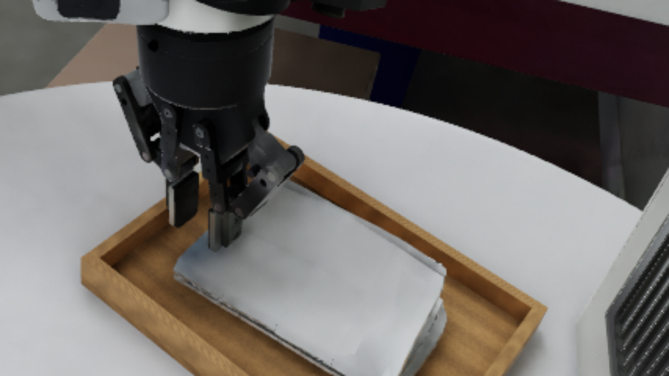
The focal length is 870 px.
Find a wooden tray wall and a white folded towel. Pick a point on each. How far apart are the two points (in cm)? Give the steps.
Wooden tray wall: pixel (201, 350), depth ≈ 49.9 cm
White folded towel: pixel (389, 331), depth ≈ 49.8 cm
Difference in the image plane ≈ 10.9 cm
Depth difference = 49.9 - 49.8 = 0.1 cm
Total distance = √(difference in the image plane² + depth difference²) = √(10.9² + 0.1²) = 10.9 cm
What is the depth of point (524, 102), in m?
2.041
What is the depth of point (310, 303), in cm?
51.7
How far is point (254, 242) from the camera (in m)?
0.553
